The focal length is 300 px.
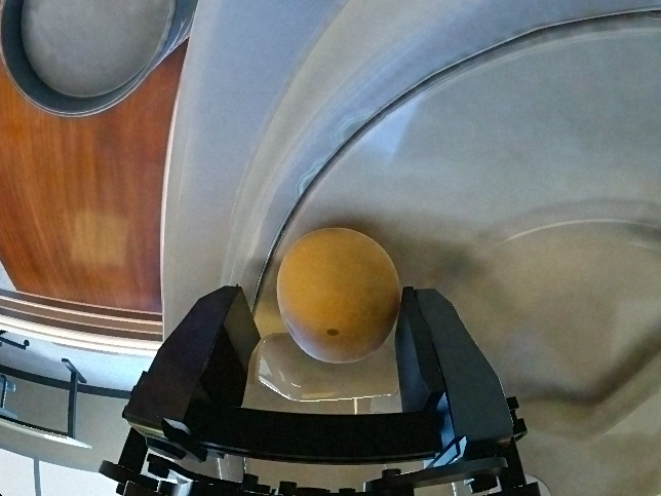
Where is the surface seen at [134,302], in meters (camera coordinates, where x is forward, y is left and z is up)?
(0.265, 0.207, -0.059)

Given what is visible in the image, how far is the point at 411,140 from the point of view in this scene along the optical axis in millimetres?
59

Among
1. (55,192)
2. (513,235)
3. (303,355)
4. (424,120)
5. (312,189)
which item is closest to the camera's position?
(424,120)

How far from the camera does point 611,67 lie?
2.0 centimetres

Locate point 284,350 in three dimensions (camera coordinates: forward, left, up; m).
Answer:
(0.127, 0.021, -0.046)

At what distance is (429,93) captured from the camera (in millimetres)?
43

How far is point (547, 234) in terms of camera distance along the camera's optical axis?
0.304 feet

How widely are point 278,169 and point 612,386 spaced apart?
0.128 m

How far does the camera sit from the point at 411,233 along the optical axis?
10.7 centimetres

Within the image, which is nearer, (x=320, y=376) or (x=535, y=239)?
(x=535, y=239)

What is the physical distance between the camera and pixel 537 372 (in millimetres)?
90

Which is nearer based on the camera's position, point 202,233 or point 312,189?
point 312,189

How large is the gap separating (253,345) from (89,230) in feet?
0.644

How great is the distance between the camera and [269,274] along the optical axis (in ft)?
0.364

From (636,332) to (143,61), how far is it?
0.181 meters

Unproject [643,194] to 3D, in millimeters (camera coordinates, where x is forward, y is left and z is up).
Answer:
(48, -86, 14)

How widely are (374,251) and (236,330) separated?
46 millimetres

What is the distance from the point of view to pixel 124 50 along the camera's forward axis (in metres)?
0.062

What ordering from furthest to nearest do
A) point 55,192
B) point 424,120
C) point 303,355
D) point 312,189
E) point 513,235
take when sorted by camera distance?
point 55,192 → point 303,355 → point 513,235 → point 312,189 → point 424,120

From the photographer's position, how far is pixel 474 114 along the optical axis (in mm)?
46

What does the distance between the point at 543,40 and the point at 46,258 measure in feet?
1.109

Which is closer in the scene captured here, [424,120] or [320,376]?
[424,120]

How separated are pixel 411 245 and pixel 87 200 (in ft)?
0.721
